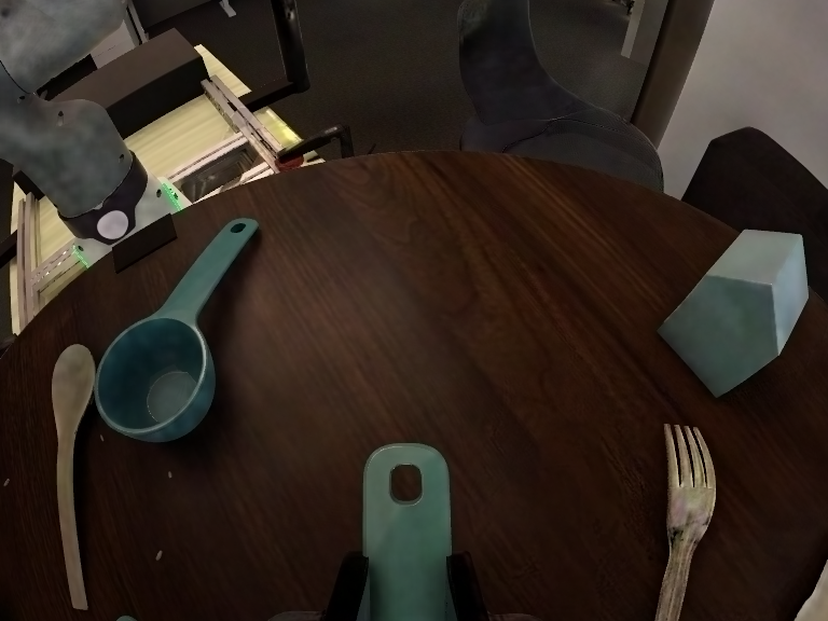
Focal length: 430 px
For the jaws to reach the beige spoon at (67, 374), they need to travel twenty centimetres left, four centimetres up and nine centimetres forward.
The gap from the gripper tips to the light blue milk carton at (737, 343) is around seventeen centimetres.
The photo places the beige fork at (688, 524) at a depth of fourteen centimetres.
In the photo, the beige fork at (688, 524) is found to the right of the gripper.
